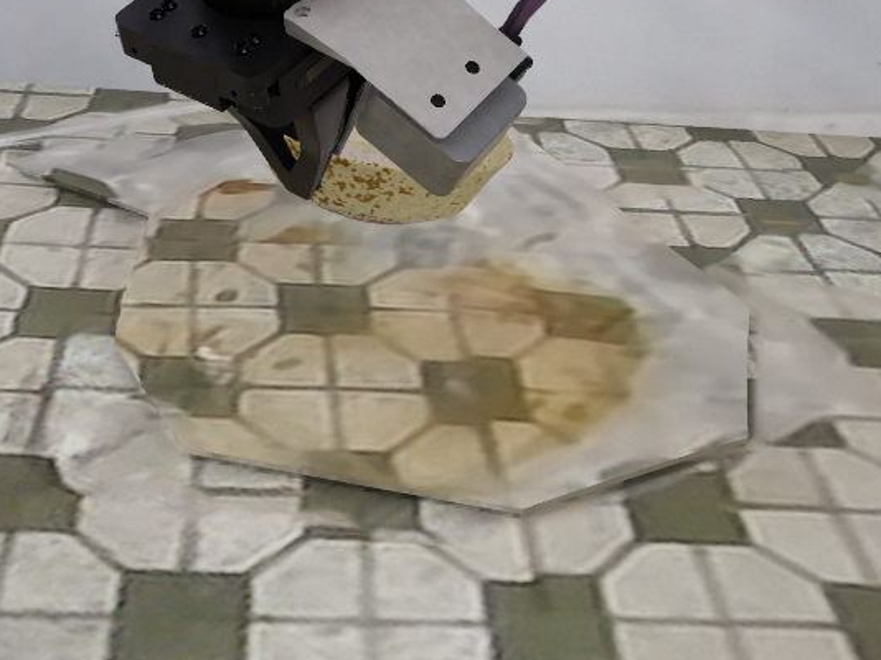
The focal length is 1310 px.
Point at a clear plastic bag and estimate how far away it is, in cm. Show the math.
Pixel: (253, 282)
Edges: (120, 313), (748, 325)
Size in the image = sqrt((748 - 120)**2 + (325 - 313)**2) = 628 px
Actual size ~ 28.9 cm
Depth = focal length * actual size / size in the image = 1310 * 28.9 / 628 = 60.3 cm
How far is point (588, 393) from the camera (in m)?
0.547
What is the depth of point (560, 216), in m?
0.691
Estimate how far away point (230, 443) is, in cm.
49.9
